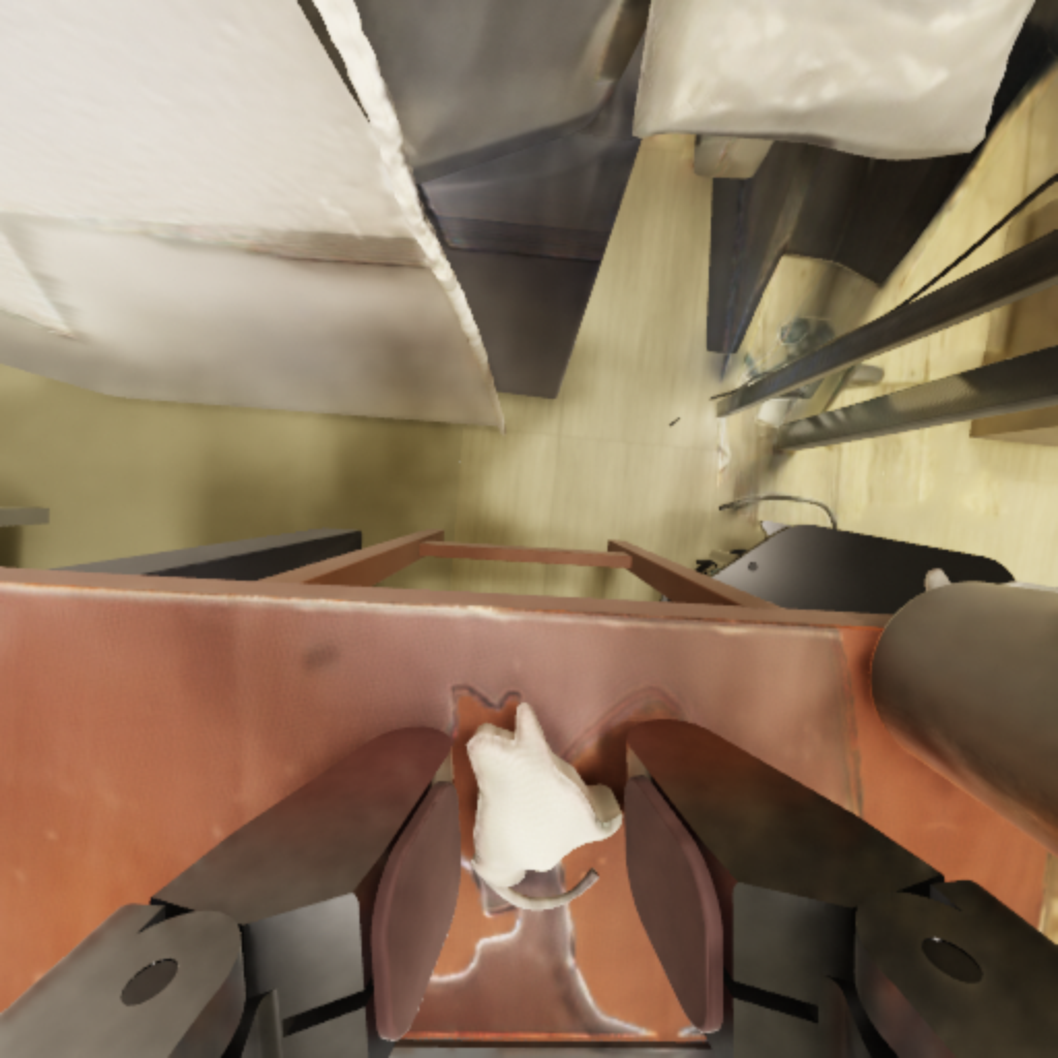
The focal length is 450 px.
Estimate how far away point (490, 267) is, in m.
0.370
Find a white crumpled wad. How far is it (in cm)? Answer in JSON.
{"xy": [536, 833], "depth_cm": 9.7}
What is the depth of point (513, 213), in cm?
29.5
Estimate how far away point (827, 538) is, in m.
0.604
